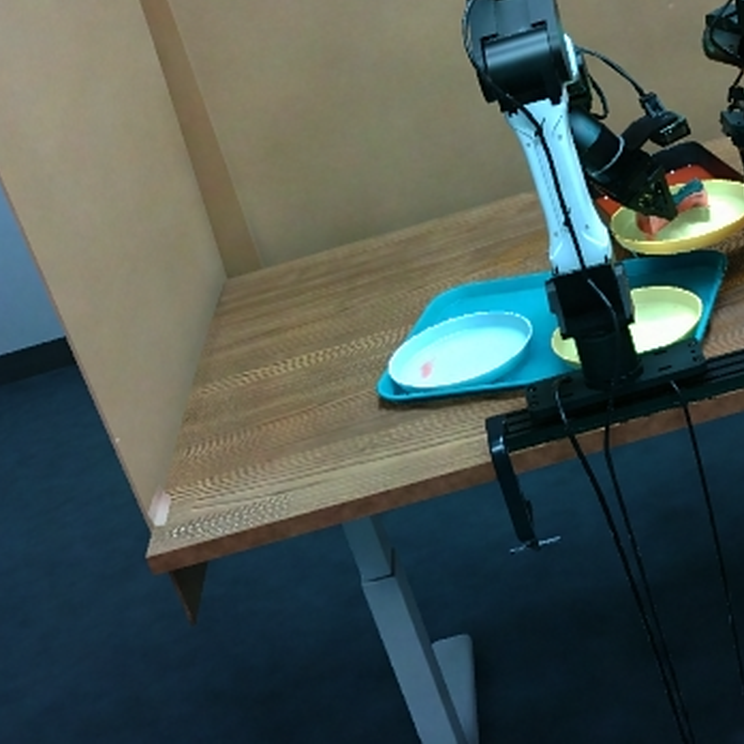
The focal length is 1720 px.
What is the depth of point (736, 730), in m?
2.499
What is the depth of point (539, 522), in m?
3.175
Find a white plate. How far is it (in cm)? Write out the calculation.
Location: (469, 358)
Endpoints: (389, 367), (529, 338)
Apparent size = √((529 - 389)² + (367 - 338)²) = 143 px
Real size ≈ 17.9 cm
Depth = focal length · real size / apparent size = 1720 · 17.9 / 143 = 215.3 cm
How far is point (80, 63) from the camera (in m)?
2.211
